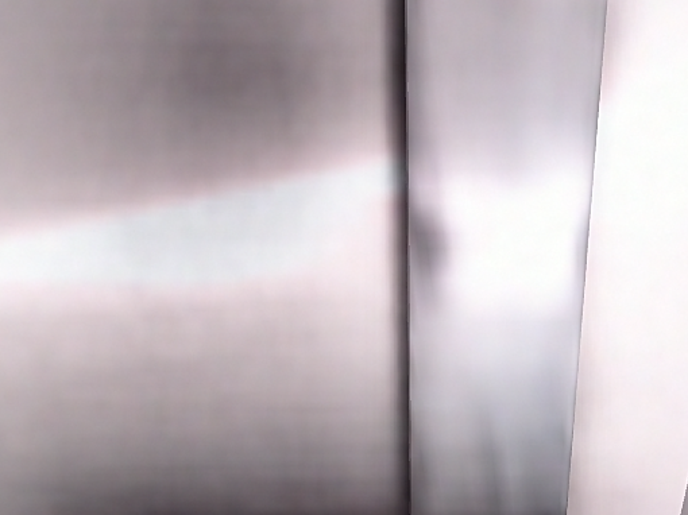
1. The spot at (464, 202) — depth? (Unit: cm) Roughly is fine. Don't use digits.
nine centimetres
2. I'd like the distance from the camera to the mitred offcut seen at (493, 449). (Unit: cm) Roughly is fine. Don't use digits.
ten centimetres
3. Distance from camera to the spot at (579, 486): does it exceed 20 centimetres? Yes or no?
no
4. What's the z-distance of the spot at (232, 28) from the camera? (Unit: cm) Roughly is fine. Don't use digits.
ten centimetres
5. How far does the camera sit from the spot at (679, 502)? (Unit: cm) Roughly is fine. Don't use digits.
eleven centimetres
